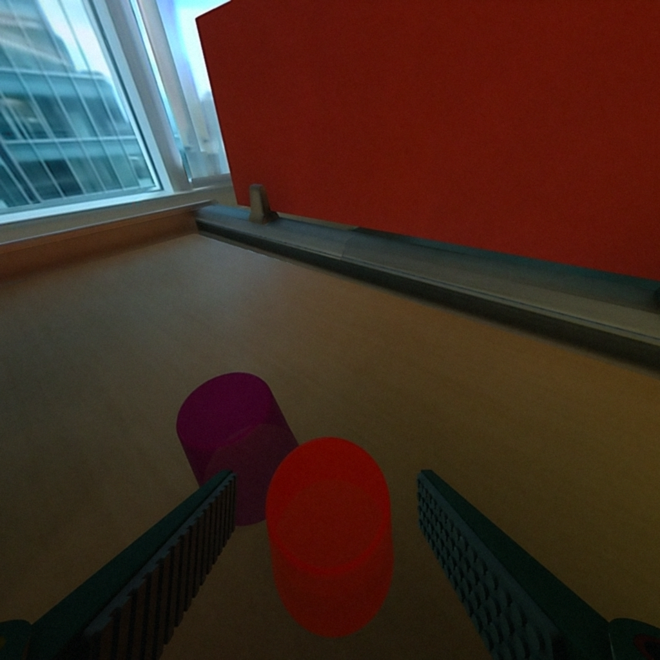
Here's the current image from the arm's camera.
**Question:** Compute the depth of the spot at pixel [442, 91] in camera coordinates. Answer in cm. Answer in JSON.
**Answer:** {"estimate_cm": 30.3}

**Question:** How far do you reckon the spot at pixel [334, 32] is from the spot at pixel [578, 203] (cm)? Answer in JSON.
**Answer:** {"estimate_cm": 37.5}

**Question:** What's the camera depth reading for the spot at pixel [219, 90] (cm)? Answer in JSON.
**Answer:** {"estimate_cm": 50.2}

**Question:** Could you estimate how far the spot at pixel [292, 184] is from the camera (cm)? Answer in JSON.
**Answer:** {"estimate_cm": 51.0}

